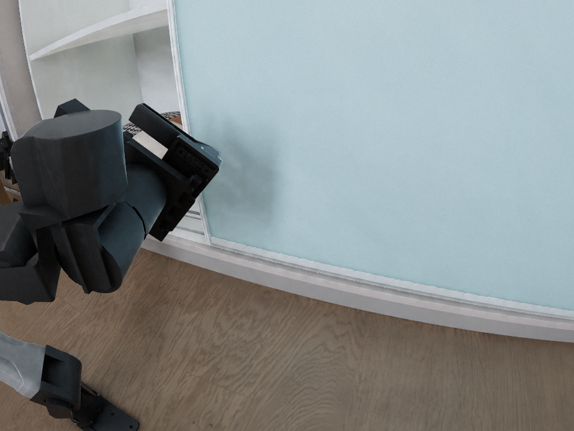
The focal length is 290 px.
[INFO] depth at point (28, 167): 11.8cm
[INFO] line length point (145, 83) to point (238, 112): 92.8cm
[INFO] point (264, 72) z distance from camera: 32.6cm
